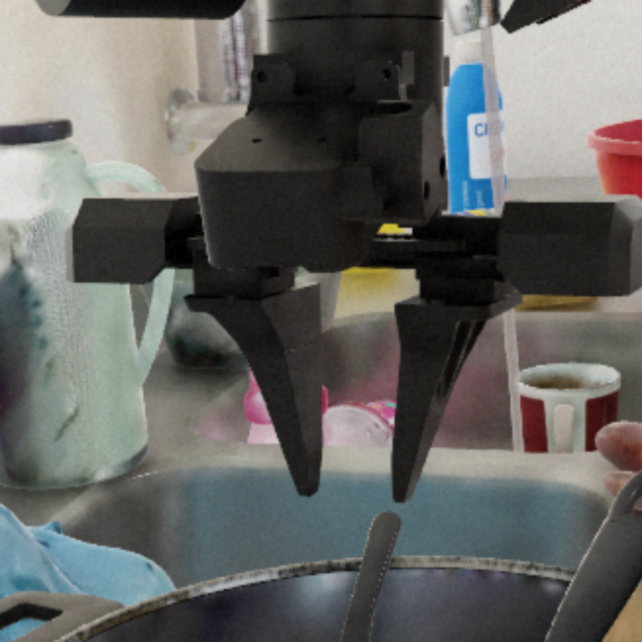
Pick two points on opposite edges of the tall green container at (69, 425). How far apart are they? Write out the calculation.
Real span ≈ 21.9 cm
Opposite edges: (42, 143), (99, 480)
Apparent span = √((99 − 42)² + (480 − 143)²) = 342 px
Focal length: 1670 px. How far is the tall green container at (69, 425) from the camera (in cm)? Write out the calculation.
Distance = focal length × real span ÷ apparent span = 1670 × 21.9 ÷ 342 = 106.9 cm
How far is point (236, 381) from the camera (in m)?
1.318
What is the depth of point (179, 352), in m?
1.364
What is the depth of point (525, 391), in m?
1.373
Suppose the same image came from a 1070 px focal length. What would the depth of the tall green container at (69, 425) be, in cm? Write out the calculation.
Distance = focal length × real span ÷ apparent span = 1070 × 21.9 ÷ 342 = 68.5 cm
